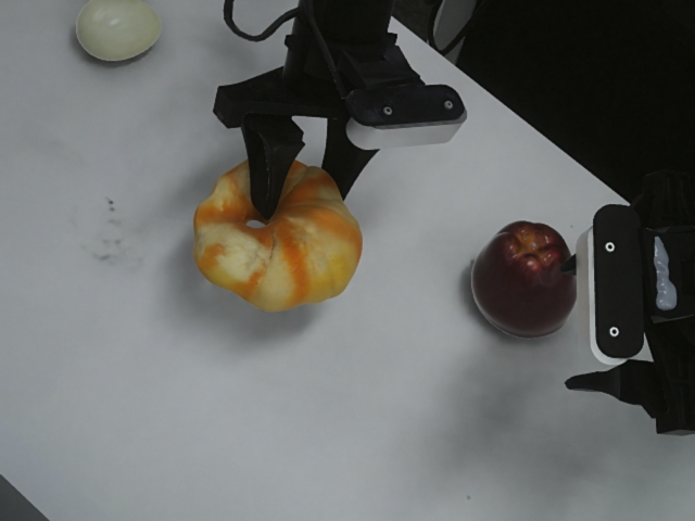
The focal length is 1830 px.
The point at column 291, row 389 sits 1.24 metres from the camera.
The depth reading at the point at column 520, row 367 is 1.28 metres.
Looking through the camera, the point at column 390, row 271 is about 1.30 metres away.
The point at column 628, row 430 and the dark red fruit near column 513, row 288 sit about 0.13 metres from each other.
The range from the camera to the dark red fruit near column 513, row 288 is 1.23 metres.
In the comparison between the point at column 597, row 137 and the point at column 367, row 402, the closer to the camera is the point at column 367, row 402.
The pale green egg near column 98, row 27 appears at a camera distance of 1.31 metres.
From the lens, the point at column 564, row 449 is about 1.25 metres away.
